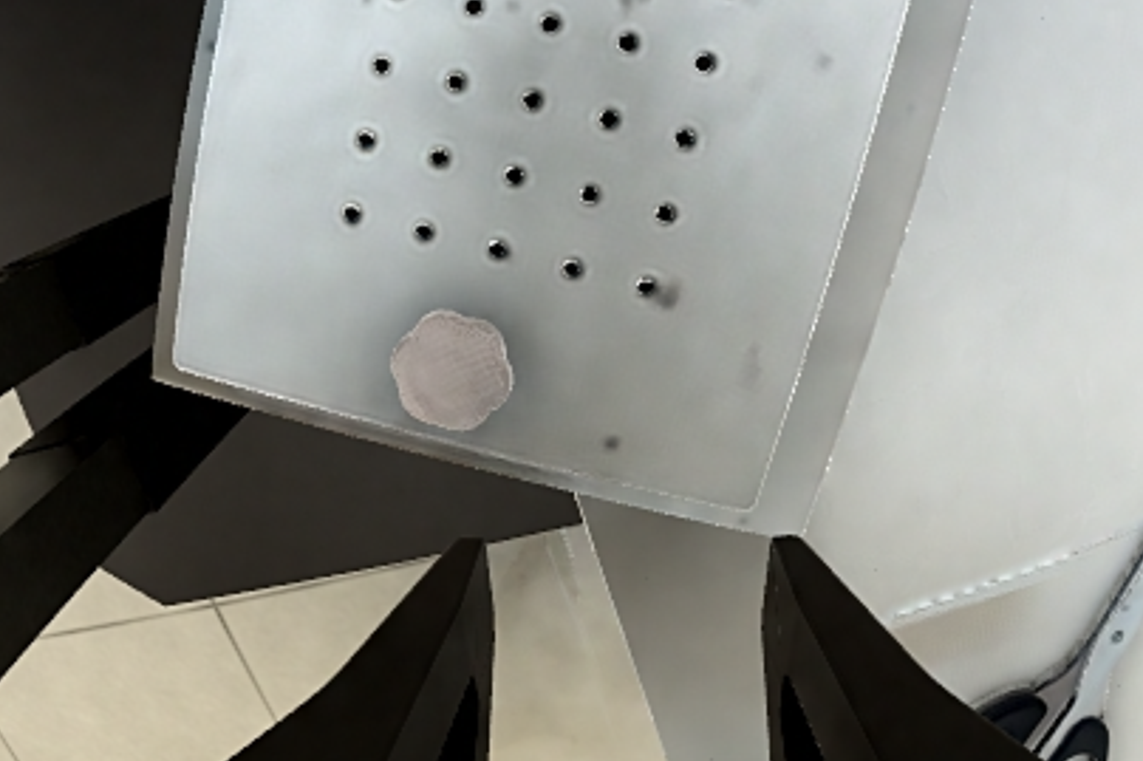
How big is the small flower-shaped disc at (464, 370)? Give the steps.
True span ≈ 1.6 cm
Edge pixels: (391, 370), (511, 370)
Apparent span = 511 - 391 = 120 px
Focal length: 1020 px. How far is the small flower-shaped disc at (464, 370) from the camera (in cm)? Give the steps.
Depth = focal length · true span / apparent span = 1020 · 1.6 / 120 = 13.6 cm
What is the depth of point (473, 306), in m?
0.133
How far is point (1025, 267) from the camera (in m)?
0.280
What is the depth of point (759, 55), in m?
0.123
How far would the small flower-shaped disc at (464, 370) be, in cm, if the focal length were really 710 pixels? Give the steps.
Depth = focal length · true span / apparent span = 710 · 1.6 / 120 = 9.5 cm
